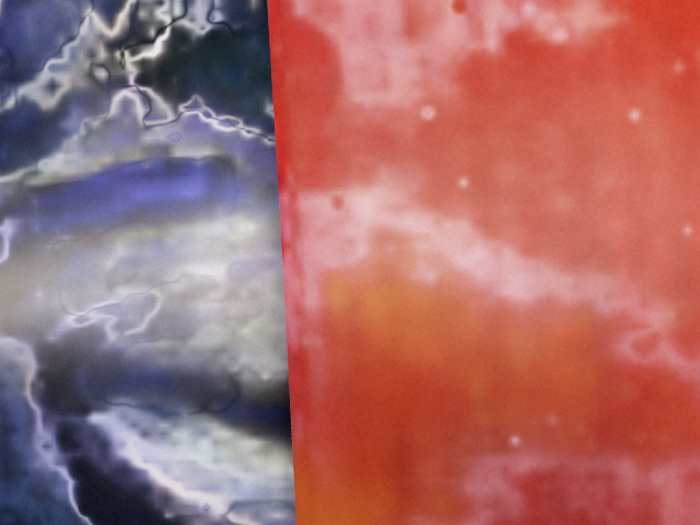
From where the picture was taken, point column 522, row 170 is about 135mm away.
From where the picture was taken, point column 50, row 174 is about 147mm away.
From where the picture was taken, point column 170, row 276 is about 147mm away.
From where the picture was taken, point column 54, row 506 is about 149mm away.
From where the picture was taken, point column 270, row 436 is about 148mm away.
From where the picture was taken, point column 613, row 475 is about 137mm away.
